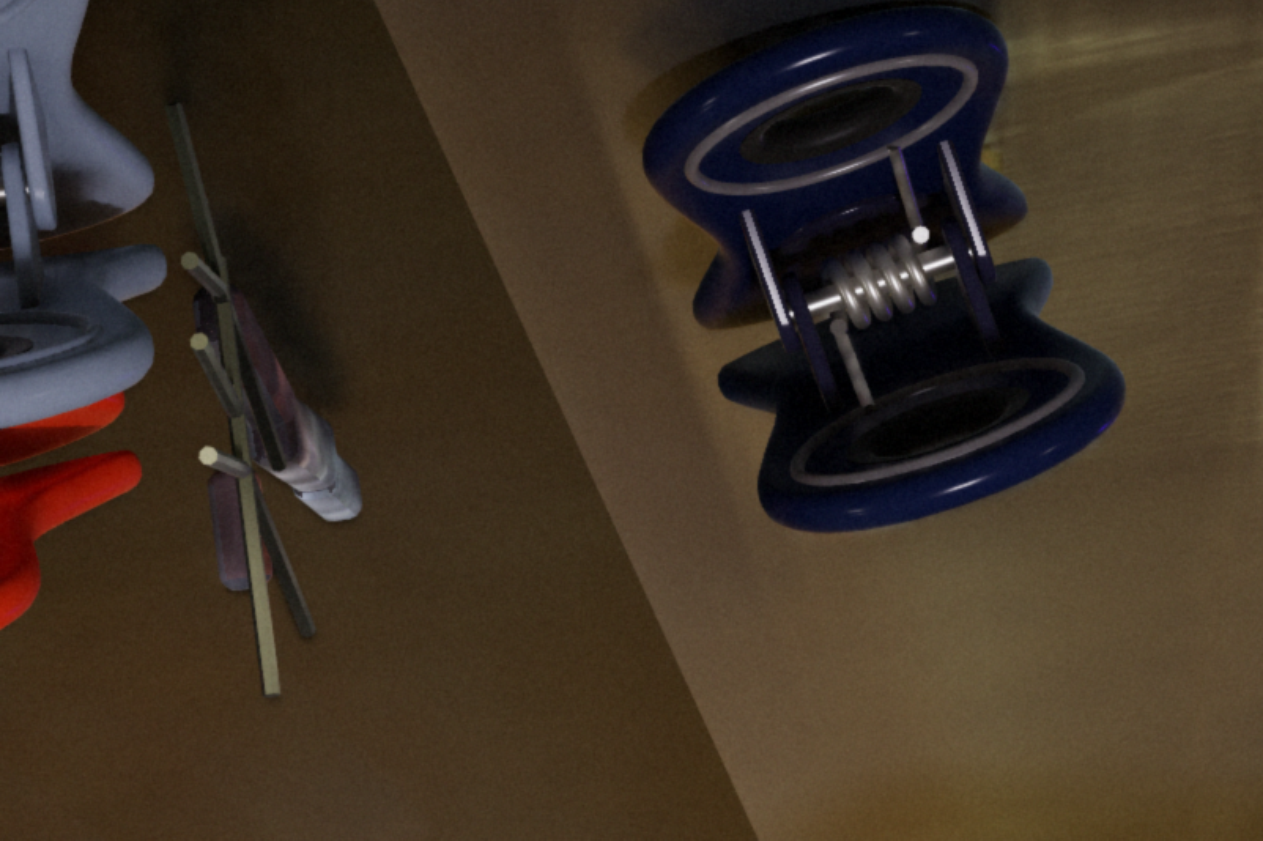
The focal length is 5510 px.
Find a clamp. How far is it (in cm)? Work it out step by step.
Position in the image: (1000, 380)
Opposite edges: (798, 33), (964, 505)
Size in pixels = sqrt((964 - 798)^2 + (505 - 33)^2) = 500 px
Physical size: about 4.3 cm
Distance from the camera = focal length * physical size / size in pixels = 5510 * 4.3 / 500 = 47.4 cm
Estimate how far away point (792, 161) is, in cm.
49.7
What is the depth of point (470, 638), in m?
0.744
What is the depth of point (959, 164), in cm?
50.4
